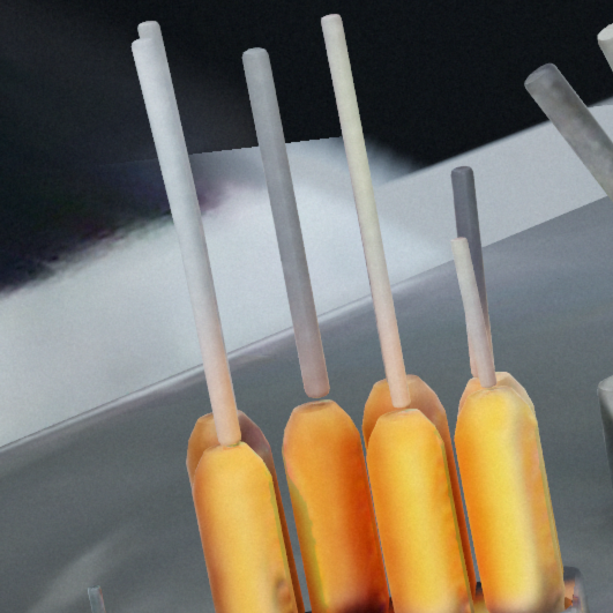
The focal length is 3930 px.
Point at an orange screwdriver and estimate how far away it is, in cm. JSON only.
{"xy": [412, 537], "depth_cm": 59.9}
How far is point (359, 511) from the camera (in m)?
0.612
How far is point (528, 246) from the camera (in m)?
1.066
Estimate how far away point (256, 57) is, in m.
0.596
